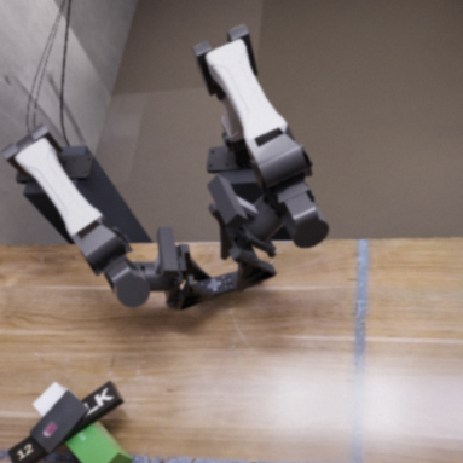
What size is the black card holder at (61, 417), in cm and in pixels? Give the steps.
Physical size ≈ 10.0 cm
Edges: (40, 443), (79, 399)
Apparent size = √((79 - 40)² + (443 - 399)²) = 59 px
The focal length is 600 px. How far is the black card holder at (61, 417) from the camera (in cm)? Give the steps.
Depth = focal length × physical size / apparent size = 600 × 10.0 / 59 = 101.7 cm
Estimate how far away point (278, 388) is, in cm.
113.4
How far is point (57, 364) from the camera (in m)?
1.250
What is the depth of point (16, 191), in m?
2.145
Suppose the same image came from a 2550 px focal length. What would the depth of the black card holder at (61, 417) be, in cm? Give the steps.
Depth = focal length × physical size / apparent size = 2550 × 10.0 / 59 = 432.2 cm
